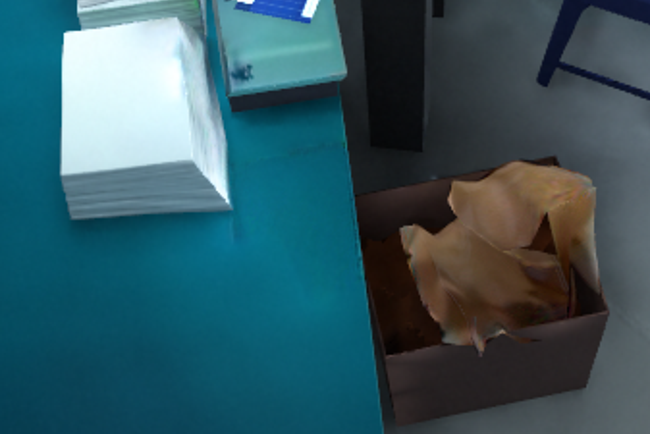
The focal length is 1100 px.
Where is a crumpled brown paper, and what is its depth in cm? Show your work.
Location: (494, 207)
Edges: (417, 289), (593, 214)
Size in pixels = sqrt((593 - 417)^2 + (289 - 214)^2) = 191 px
Real size ≈ 38.8 cm
Depth = focal length * real size / size in pixels = 1100 * 38.8 / 191 = 223.5 cm
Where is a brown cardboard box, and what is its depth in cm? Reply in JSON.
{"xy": [560, 355], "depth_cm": 233.9}
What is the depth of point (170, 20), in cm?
217.8
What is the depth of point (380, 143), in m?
2.920
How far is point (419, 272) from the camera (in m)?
2.271
